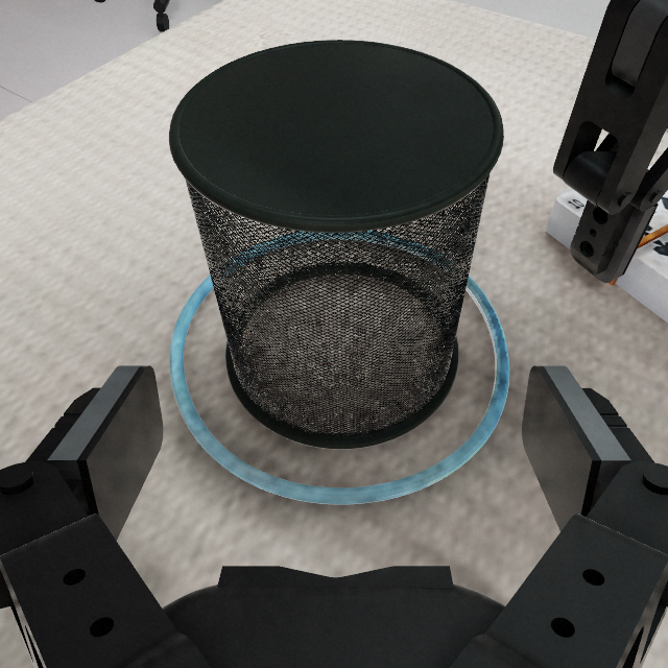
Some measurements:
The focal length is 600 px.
The estimate for the length of the black mesh pen cup at pixel <351, 122> is 5.0 inches.
The real-world width of the black mesh pen cup at pixel <351, 122> is close to 2.9 inches.
The image puts the light blue ring at pixel <485, 309> at a depth of 9.3 inches.
distance from the black mesh pen cup at pixel <351, 122> to the light blue ring at pixel <485, 309> is roughly 4.3 inches
Measured from the camera, the black mesh pen cup at pixel <351, 122> is 5.9 inches away.
